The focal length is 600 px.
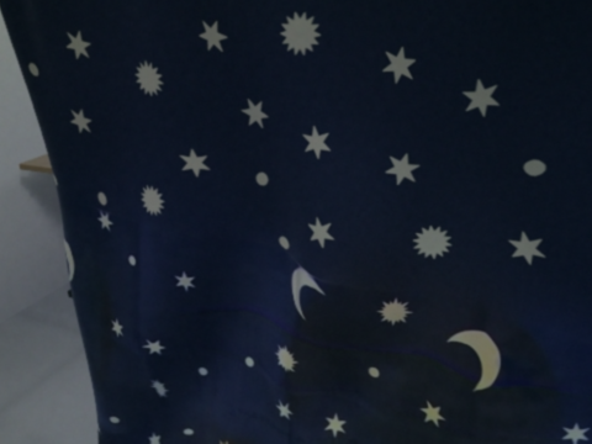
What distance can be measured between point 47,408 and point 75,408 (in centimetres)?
11.2

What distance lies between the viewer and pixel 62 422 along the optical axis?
2.203 metres

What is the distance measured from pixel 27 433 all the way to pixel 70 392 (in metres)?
0.235

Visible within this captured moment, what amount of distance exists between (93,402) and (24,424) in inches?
9.80

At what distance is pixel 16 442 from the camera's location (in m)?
2.119

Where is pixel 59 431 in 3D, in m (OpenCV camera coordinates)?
(-0.853, 0.754, 2.161)

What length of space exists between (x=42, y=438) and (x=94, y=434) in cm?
18.4

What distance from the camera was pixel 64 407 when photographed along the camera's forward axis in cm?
227.9

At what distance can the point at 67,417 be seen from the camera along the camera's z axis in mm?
2226

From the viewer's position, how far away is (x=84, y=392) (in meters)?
2.355

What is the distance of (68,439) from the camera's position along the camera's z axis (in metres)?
2.118

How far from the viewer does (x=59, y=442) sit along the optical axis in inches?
83.01

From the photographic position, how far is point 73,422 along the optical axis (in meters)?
2.200

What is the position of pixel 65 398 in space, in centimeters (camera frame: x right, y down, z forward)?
(-89.3, 68.7, 232.6)

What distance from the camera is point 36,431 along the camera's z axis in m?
2.167

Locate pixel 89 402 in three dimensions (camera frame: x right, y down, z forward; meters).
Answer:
(-0.792, 0.693, 2.298)

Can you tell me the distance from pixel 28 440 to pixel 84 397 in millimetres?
258

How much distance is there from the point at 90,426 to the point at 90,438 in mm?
66
